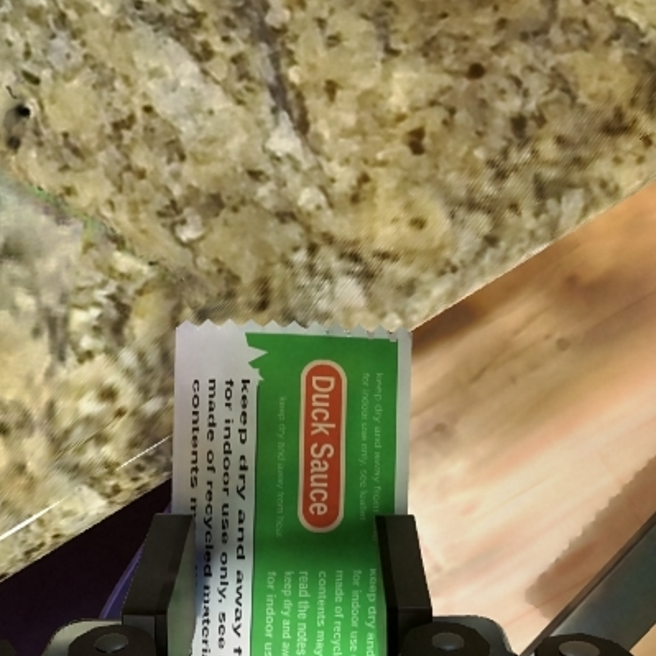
How far away from the viewer does pixel <277, 362> sit, in centimetres?
Answer: 20.4 centimeters
Can you measure pixel <346, 38> to pixel <78, 281>, in centimetres?
Answer: 13.0 centimeters
farther from camera: pixel <346, 38> than pixel <255, 418>?
Answer: Yes
Estimate the distance between the camera and pixel <66, 221>. Measure in centimetres.
Answer: 40.3 centimeters
